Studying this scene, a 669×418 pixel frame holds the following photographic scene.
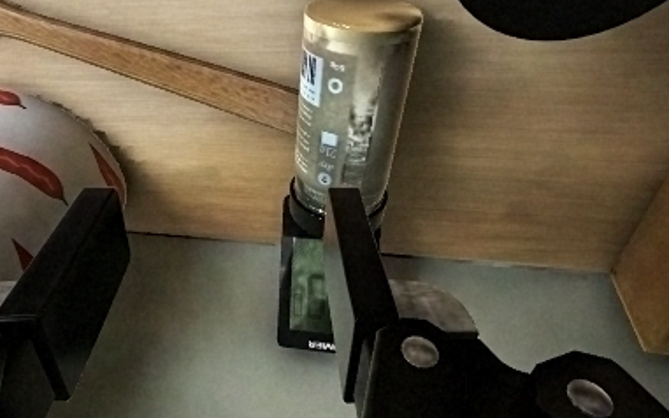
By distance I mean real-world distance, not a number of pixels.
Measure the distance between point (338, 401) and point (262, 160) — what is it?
14.3 centimetres

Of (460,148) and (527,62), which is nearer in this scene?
(527,62)

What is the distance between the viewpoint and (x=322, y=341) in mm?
262

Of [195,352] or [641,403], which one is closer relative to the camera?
[641,403]

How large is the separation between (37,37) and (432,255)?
10.82 inches

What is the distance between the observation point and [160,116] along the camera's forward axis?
0.818 feet

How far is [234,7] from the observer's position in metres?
0.198

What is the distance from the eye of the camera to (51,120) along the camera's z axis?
23.8cm

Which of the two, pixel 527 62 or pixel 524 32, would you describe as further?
pixel 527 62

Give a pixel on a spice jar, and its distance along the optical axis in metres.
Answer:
(343, 127), 0.182 metres

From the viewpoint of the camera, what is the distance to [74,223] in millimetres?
79

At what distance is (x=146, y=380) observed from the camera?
26.3 cm

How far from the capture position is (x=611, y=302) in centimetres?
30.3

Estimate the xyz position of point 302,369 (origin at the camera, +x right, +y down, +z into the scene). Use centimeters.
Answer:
(-2.2, 9.2, 27.0)

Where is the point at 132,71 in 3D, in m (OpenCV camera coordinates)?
(-0.110, -0.075, 0.216)

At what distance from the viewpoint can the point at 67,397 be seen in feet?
0.241

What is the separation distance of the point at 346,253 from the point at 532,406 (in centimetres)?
3.3

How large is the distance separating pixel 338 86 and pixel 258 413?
18.5cm
